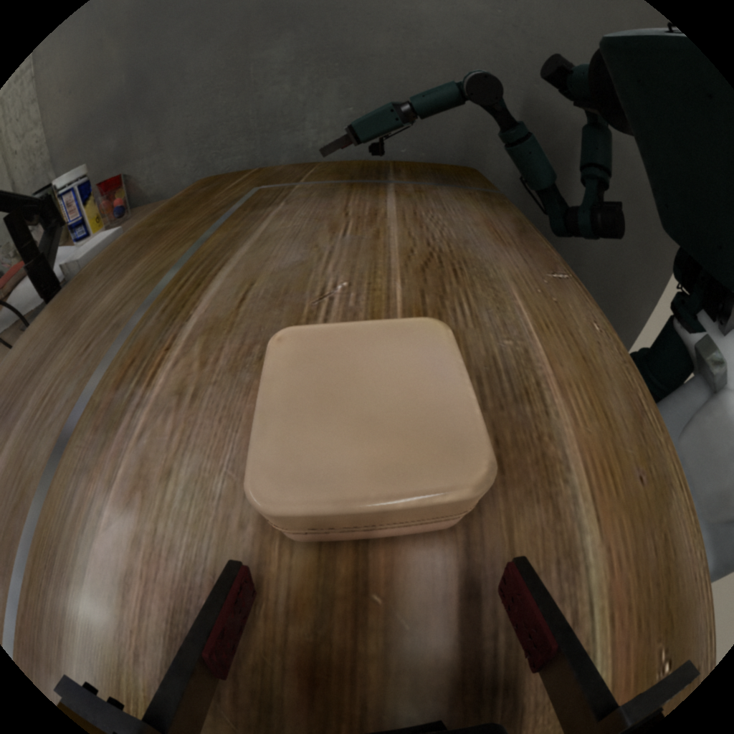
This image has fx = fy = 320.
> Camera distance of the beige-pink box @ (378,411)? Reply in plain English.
About 12.2 centimeters from the camera.
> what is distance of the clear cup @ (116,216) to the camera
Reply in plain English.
It's roughly 61.3 centimeters from the lens.
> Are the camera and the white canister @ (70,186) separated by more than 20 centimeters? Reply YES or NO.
YES
